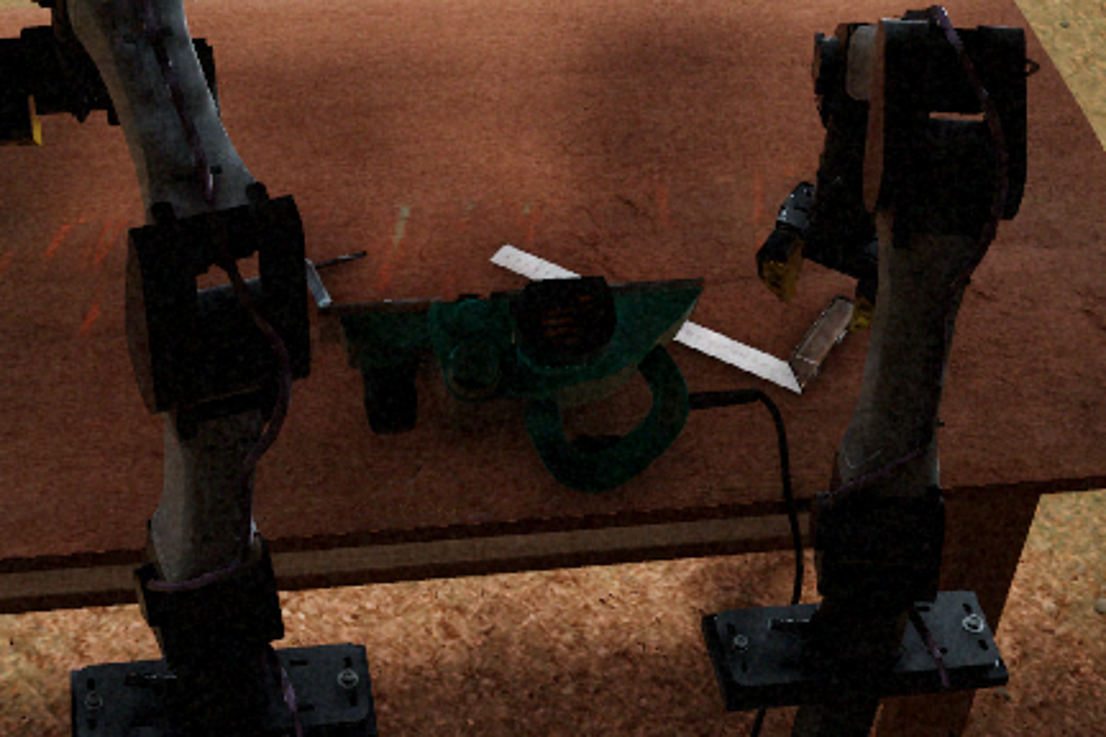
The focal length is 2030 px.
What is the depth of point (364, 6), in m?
2.048
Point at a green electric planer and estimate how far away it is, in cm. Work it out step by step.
Position in the image: (549, 349)
Endpoints: (528, 284), (552, 475)
Apparent size = √((552 − 528)² + (475 − 284)²) = 193 px
True size ≈ 15.5 cm
Depth = focal length × true size ÷ apparent size = 2030 × 15.5 ÷ 193 = 163.0 cm
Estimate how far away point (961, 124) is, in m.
1.283
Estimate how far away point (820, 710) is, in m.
1.504
